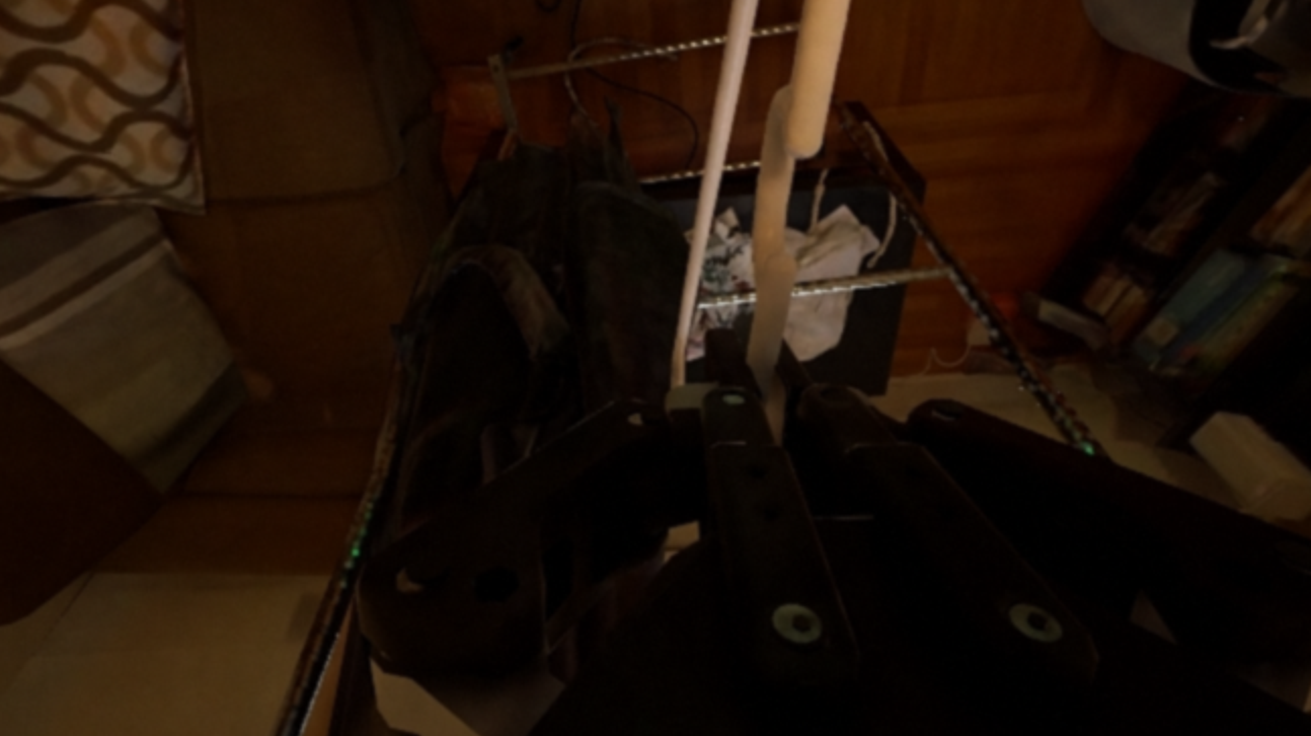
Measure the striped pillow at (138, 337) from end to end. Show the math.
Physical span ~ 56.2 cm
Edges: (7, 223), (228, 416)
Apparent span = sqrt((228 - 7)**2 + (416 - 223)**2) = 293 px
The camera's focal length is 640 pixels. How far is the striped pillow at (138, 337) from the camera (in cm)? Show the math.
Depth = focal length * physical span / apparent span = 640 * 56.2 / 293 = 122.8 cm
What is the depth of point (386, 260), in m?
1.274
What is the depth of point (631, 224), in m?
0.654
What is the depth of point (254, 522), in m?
1.463
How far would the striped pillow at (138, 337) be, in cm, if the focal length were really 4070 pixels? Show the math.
Depth = focal length * physical span / apparent span = 4070 * 56.2 / 293 = 780.7 cm
